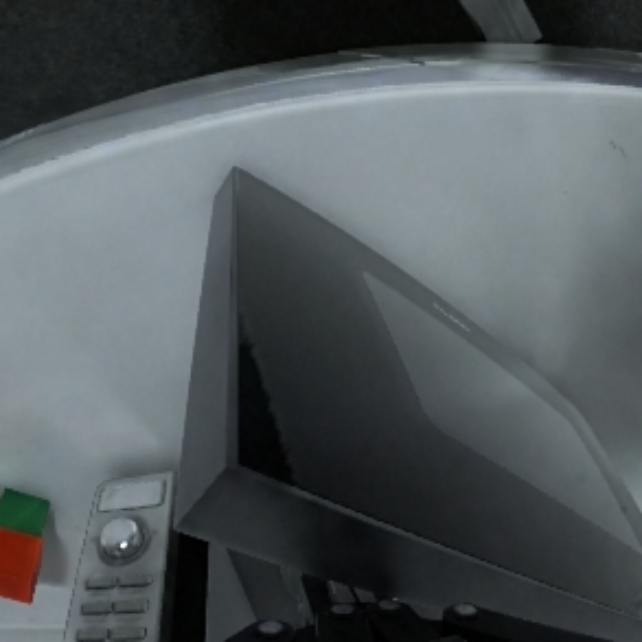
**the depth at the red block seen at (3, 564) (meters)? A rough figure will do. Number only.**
0.35

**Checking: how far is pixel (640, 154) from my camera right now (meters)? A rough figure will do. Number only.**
0.33

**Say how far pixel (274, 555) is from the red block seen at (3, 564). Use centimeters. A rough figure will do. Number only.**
39

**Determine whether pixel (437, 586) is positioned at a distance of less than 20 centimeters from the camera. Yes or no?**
Yes

